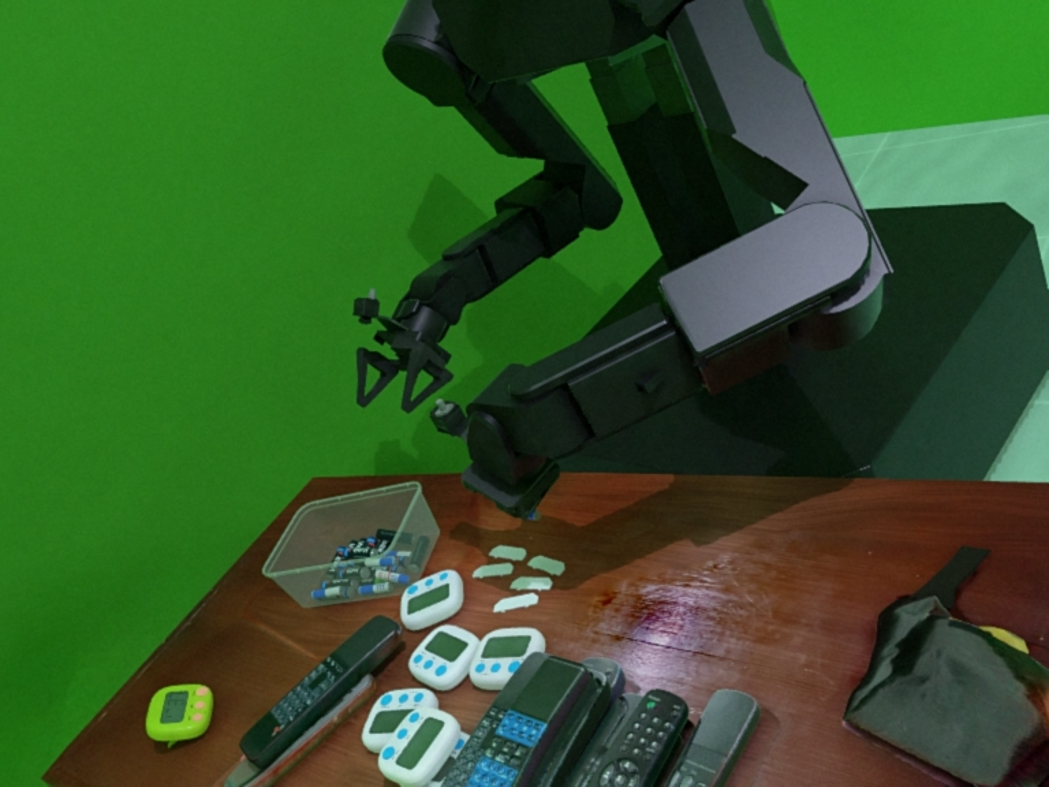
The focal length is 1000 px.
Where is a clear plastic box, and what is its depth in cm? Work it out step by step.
Pixel: (303, 556)
Edges: (263, 566), (439, 531)
Size in pixels = sqrt((439 - 263)^2 + (566 - 531)^2) = 179 px
Physical size: about 21.8 cm
Distance = focal length * physical size / size in pixels = 1000 * 21.8 / 179 = 121.8 cm
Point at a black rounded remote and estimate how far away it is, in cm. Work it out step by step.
Pixel: (656, 734)
Edges: (618, 733), (666, 758)
Size in pixels = sqrt((666 - 618)^2 + (758 - 733)^2) = 54 px
Physical size: about 4.3 cm
Distance = focal length * physical size / size in pixels = 1000 * 4.3 / 54 = 79.6 cm
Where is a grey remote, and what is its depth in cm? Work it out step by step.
Pixel: (721, 754)
Edges: (692, 733), (738, 757)
Size in pixels = sqrt((738 - 692)^2 + (757 - 733)^2) = 52 px
Physical size: about 4.2 cm
Distance = focal length * physical size / size in pixels = 1000 * 4.2 / 52 = 80.8 cm
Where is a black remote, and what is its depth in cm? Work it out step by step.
Pixel: (272, 746)
Edges: (247, 758), (394, 621)
Size in pixels = sqrt((394 - 247)^2 + (758 - 621)^2) = 201 px
Physical size: about 19.8 cm
Distance = focal length * physical size / size in pixels = 1000 * 19.8 / 201 = 98.5 cm
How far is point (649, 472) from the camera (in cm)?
129.2
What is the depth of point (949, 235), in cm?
140.0
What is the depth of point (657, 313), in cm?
85.0
